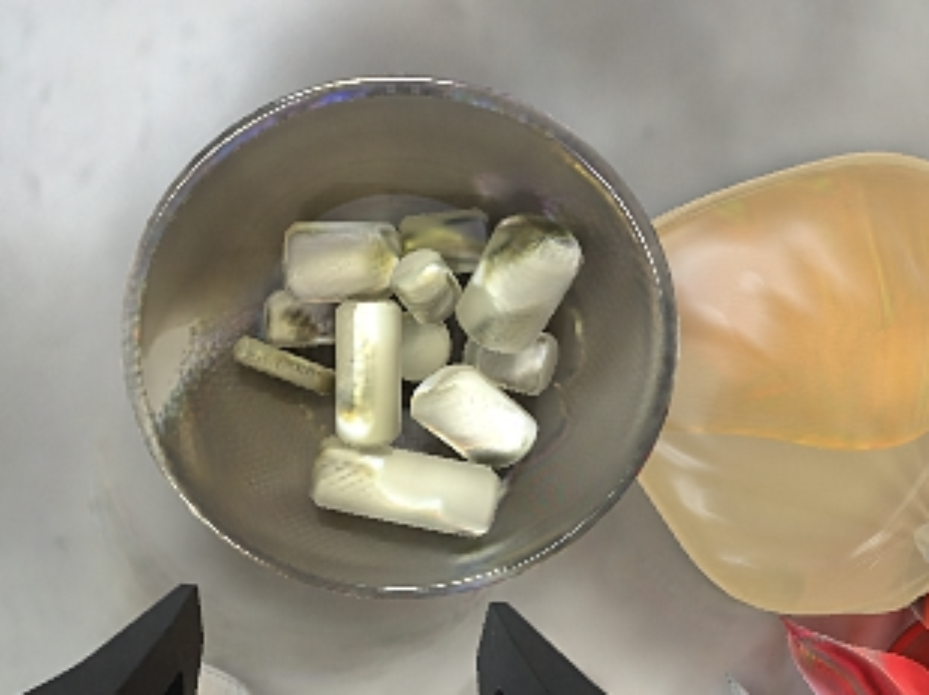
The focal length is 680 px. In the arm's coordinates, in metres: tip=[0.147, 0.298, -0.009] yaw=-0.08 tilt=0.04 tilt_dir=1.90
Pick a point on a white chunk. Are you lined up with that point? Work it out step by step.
White chunk: pixel (355, 390)
Going straight down, the gripper lands at: (356, 409)
Gap right in the image ≈ -0.001 m
Gap up in the image ≈ 0.005 m
Image right, in the arm's axes = (cos(yaw), sin(yaw)) = (cos(-0.08), sin(-0.08)) = (0.997, -0.080)
Image up, in the arm's axes = (-sin(yaw), cos(yaw)) = (0.080, 0.997)
Move = gap right × image right + gap up × image up = -0.001 × (0.997, -0.080) + 0.005 × (0.080, 0.997) = (-0.001, 0.005) m
Target = tip + move = (0.147, 0.298) + (-0.001, 0.005) = (0.146, 0.303) m
Distance to move = √((-0.001)² + 0.005²) = 0.005 m
Lined up (within 0.02 m)? 0.005 < 0.02, so yes
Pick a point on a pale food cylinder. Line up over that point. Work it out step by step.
Pale food cylinder: pixel (394, 495)
Going straight down, the gripper lands at: (356, 409)
Gap right in the image ≈ 0.012 m
Gap up in the image ≈ -0.022 m
Image right, in the arm's axes = (cos(yaw), sin(yaw)) = (cos(-0.08), sin(-0.08)) = (0.997, -0.080)
Image up, in the arm's axes = (-sin(yaw), cos(yaw)) = (0.080, 0.997)
Move = gap right × image right + gap up × image up = 0.012 × (0.997, -0.080) + (-0.022) × (0.080, 0.997) = (0.010, -0.023) m
Target = tip + move = (0.147, 0.298) + (0.010, -0.023) = (0.157, 0.275) m
Distance to move = √(0.010² + (-0.023)²) = 0.025 m
Lined up before the move (within 0.02 m)? 0.025 ≥ 0.02, so no
